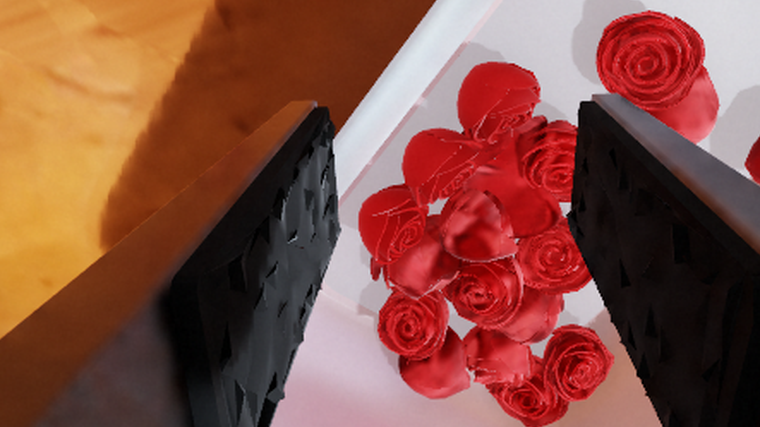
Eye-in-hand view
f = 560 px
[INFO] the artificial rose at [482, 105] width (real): 1 in
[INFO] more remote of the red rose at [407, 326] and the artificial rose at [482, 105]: The red rose
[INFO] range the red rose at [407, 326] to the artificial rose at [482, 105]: 4 in
